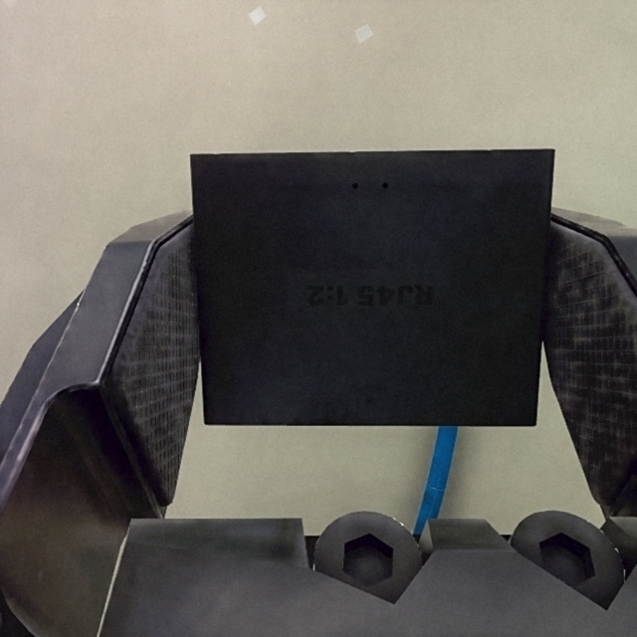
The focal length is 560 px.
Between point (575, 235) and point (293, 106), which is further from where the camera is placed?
point (293, 106)

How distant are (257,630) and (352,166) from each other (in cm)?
7.2

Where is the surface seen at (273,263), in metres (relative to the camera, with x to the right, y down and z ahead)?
(-0.007, -0.009, 0.089)

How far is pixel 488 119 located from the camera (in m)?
0.166

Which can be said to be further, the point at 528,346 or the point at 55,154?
the point at 55,154

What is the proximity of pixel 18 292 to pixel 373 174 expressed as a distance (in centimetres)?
15.5

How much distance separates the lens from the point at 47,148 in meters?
0.195

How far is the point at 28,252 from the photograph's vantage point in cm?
19.3

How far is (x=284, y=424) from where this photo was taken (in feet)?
0.309

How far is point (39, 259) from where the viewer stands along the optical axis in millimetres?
192

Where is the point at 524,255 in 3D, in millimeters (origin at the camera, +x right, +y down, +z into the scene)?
(32, -10, 87)

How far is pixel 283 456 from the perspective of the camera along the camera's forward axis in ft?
0.557

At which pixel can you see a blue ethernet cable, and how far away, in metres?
(437, 474), 0.150 metres

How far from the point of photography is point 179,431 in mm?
80

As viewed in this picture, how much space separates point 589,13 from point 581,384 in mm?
136

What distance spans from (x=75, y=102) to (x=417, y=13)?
119 millimetres

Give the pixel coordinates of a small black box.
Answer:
[425,299]

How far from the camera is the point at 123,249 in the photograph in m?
0.073

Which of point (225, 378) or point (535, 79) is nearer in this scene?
point (225, 378)
